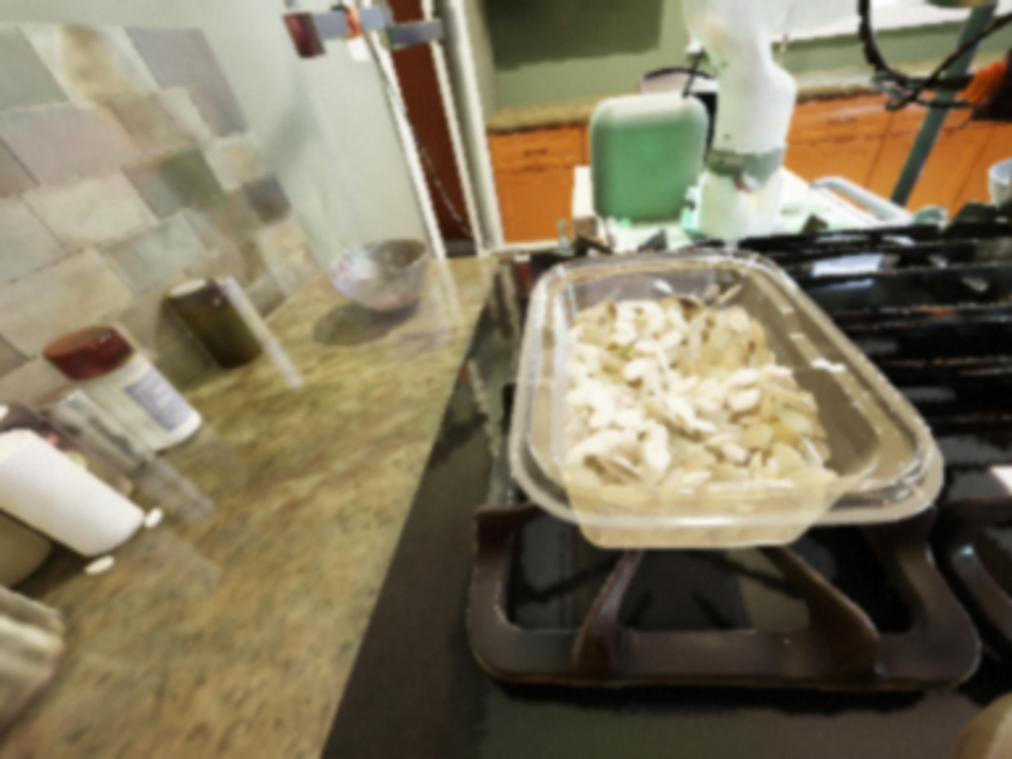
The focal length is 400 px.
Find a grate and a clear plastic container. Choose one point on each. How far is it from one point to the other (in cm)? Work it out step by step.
Grate: pixel (826, 654), depth ≈ 16.2 cm
Clear plastic container: pixel (878, 462), depth ≈ 12.9 cm
Gap across the image ≈ 8.6 cm
Depth gap = 16.2 − 12.9 = 3.3 cm
Distance = √(gap across the image² + depth gap²) = √(8.6² + 3.3²) = 9.2 cm
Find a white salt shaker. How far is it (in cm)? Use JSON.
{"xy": [98, 509], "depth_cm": 26.5}
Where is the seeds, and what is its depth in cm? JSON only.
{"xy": [784, 430], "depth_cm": 17.0}
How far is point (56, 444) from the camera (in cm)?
26.9
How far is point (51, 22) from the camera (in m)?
0.334
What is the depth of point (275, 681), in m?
0.207
